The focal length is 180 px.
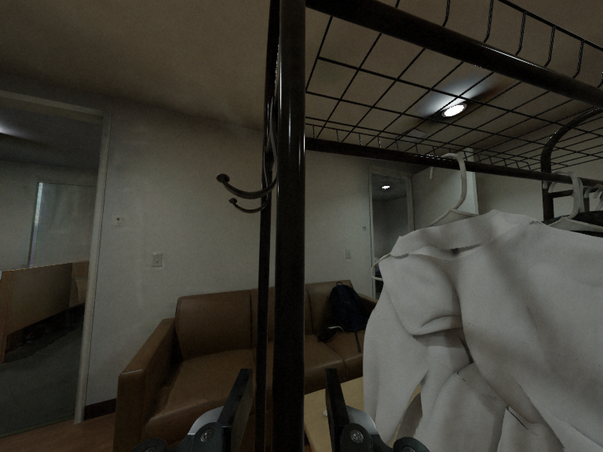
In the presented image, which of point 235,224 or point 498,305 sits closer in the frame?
point 498,305

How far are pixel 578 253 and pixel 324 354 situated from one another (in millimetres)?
1547

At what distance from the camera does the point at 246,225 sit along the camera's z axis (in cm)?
193.0

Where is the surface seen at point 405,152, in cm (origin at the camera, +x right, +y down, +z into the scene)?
(16.0, -11.3, 28.3)

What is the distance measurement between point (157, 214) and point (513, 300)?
2.10m

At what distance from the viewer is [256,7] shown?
0.98m

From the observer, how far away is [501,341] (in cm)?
21.3

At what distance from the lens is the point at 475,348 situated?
23.6cm

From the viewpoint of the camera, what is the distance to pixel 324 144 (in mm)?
248

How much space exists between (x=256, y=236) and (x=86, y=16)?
1.74 metres

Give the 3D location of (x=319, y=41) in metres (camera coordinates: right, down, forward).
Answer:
(0.110, -1.155, 1.147)

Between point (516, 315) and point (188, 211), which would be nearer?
point (516, 315)

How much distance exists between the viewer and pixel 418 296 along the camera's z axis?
33.2 cm

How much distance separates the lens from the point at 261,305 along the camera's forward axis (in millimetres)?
318

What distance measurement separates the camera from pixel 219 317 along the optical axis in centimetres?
154.3

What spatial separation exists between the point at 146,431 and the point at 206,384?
0.28 metres

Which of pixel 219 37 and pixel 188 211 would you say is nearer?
pixel 219 37
